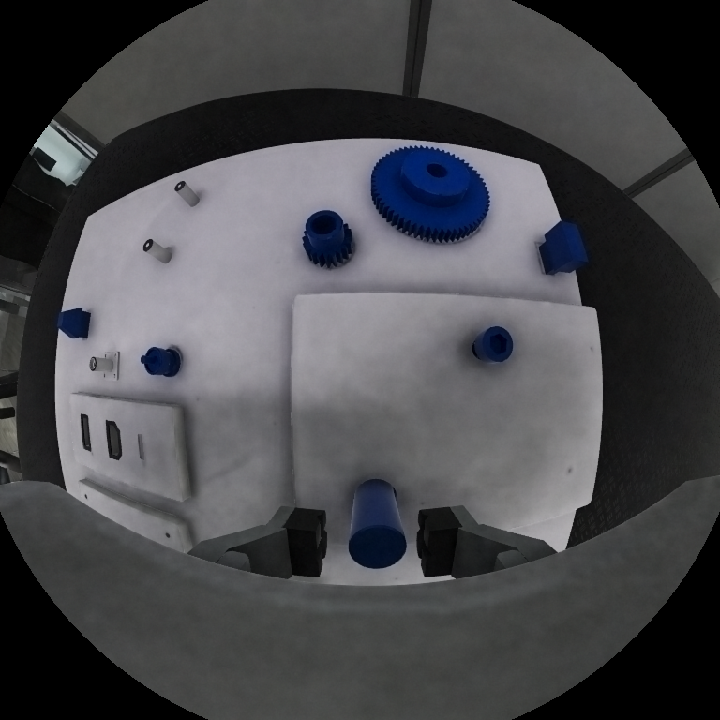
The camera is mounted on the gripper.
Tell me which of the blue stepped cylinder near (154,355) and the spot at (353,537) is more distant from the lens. The blue stepped cylinder near (154,355)
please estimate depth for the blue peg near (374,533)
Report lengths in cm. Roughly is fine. 6 centimetres
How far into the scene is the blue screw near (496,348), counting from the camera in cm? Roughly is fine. 9 centimetres
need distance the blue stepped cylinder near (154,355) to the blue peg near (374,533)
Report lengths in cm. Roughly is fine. 12 centimetres
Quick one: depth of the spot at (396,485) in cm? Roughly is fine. 10 centimetres
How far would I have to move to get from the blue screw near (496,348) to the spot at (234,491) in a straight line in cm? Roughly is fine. 13 centimetres
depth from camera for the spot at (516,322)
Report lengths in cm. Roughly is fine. 10 centimetres
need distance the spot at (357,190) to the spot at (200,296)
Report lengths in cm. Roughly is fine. 10 centimetres
